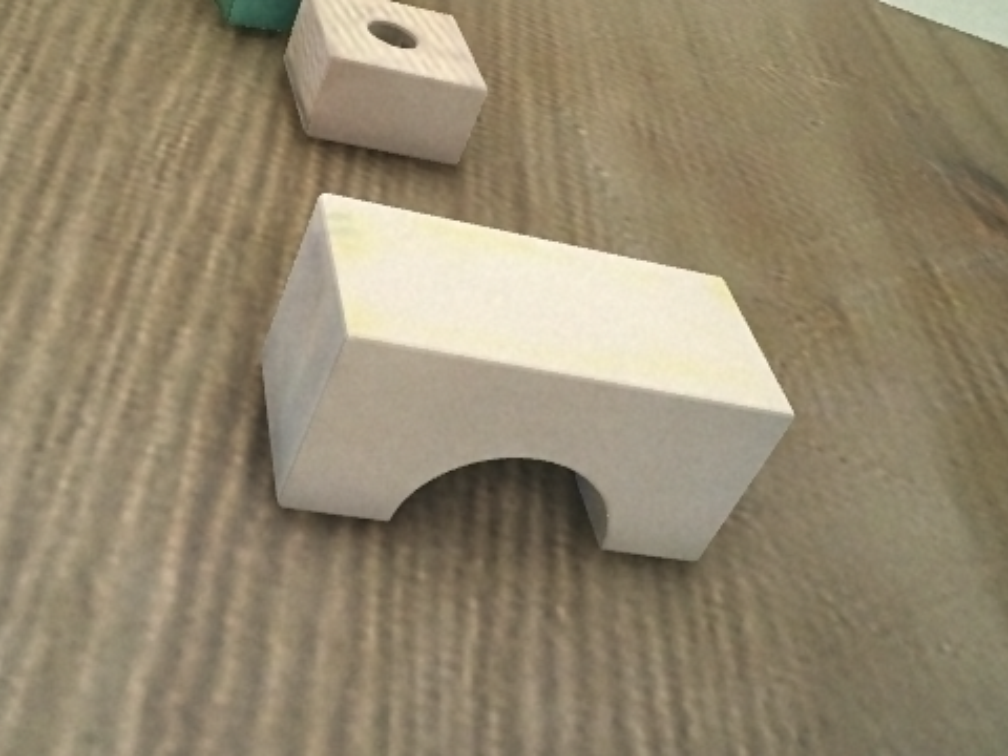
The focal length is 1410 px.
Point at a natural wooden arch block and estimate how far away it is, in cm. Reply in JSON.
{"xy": [437, 368], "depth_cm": 16.6}
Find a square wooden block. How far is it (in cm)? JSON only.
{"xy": [400, 103], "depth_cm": 25.2}
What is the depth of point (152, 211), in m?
0.219
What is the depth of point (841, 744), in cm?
18.1
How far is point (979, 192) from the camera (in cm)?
35.3
